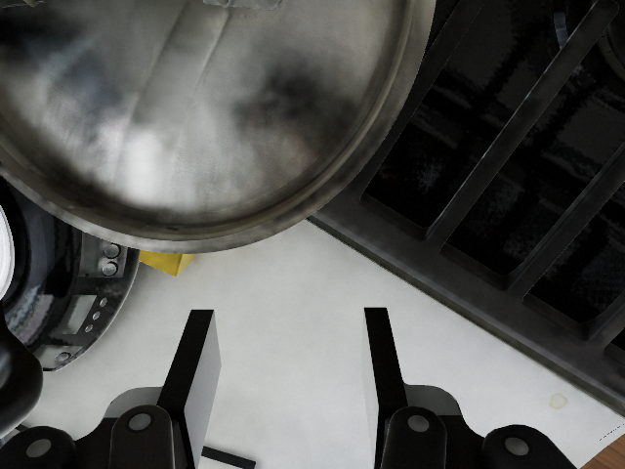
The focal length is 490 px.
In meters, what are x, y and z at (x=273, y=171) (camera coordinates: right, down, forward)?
(-0.014, -0.023, 0.183)

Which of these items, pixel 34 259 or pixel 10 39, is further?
pixel 34 259

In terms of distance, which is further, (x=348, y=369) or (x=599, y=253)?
(x=348, y=369)

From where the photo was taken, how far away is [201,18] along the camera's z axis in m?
0.155

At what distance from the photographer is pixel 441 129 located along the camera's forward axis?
0.917 feet

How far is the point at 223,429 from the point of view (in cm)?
38.0

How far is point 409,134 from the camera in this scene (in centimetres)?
28.2

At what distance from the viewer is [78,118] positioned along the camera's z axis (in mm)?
182

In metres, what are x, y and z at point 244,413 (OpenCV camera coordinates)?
(-0.051, 0.135, 0.371)

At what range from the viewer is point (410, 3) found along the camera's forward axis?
152mm

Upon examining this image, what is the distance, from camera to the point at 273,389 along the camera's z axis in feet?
1.174

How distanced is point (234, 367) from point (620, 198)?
0.277 metres

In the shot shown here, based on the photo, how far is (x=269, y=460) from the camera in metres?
0.382

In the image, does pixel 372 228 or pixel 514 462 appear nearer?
pixel 514 462

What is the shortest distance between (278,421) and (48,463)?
0.954 feet

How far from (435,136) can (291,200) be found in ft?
0.431

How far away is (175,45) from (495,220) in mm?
207
